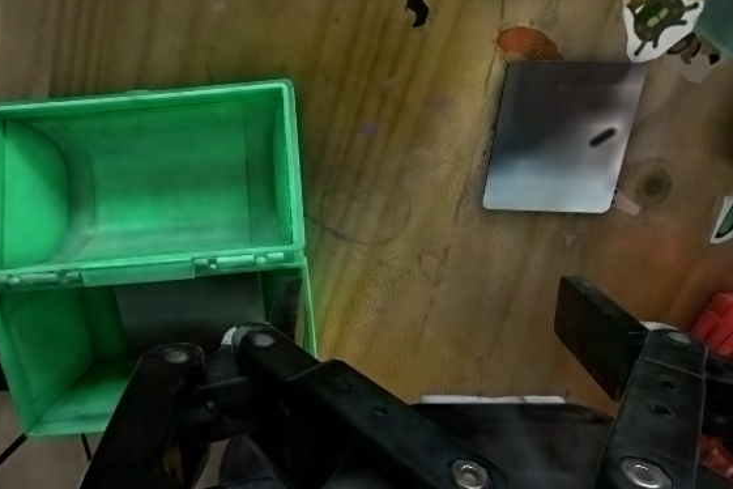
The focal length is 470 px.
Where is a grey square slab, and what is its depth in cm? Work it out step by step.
Position in the image: (582, 106)
Opposite edges: (550, 211), (577, 61)
Apparent size = sqrt((577 - 550)^2 + (211 - 61)^2) = 152 px
True size: about 7.6 cm
Distance = focal length * true size / apparent size = 470 * 7.6 / 152 = 23.5 cm
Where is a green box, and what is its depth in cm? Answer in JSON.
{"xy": [211, 208], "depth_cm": 23.8}
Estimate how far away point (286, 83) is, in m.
0.207
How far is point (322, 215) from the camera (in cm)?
25.5
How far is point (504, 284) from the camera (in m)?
0.268
